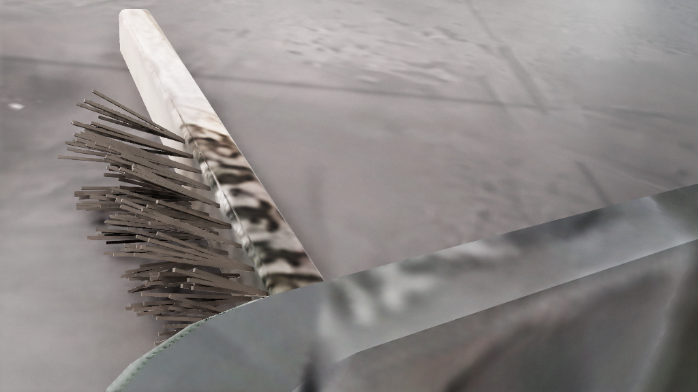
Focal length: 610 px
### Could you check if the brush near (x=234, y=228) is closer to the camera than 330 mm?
yes

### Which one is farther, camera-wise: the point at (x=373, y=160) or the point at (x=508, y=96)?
the point at (x=508, y=96)

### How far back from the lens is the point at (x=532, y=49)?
roughly 313 mm

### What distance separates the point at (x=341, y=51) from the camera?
roughly 274 mm

